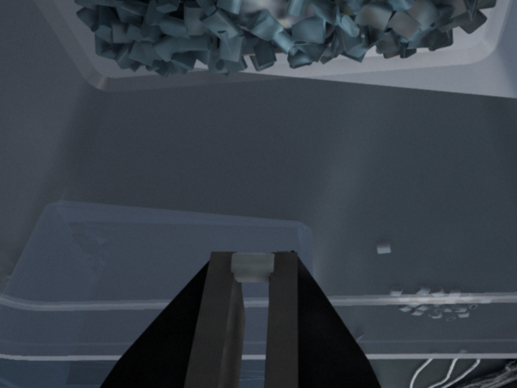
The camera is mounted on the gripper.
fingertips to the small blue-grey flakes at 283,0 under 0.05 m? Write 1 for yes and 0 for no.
0
